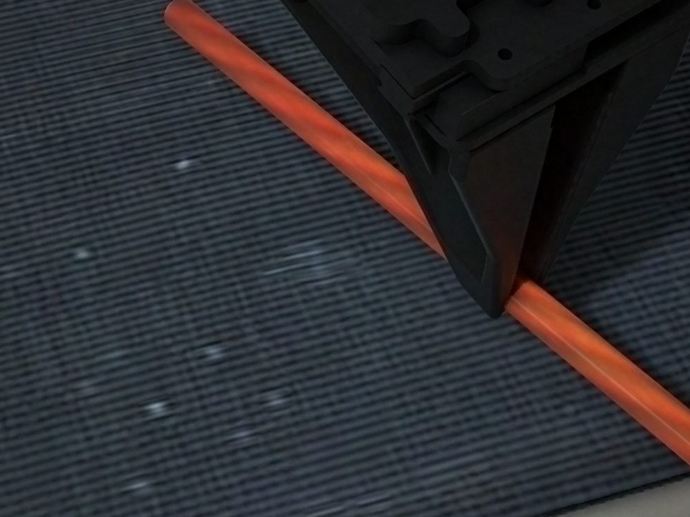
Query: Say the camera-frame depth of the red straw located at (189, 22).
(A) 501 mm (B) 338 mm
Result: (A) 501 mm
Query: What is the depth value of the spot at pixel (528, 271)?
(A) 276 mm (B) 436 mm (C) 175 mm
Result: (B) 436 mm
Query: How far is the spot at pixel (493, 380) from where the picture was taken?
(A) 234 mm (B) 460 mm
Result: (B) 460 mm
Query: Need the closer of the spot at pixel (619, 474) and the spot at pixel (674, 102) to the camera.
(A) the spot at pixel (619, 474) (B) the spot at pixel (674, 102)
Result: (A) the spot at pixel (619, 474)
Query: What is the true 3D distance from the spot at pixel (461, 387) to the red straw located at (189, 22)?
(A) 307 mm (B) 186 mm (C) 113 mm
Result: (C) 113 mm
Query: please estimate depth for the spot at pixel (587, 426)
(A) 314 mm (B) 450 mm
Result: (B) 450 mm
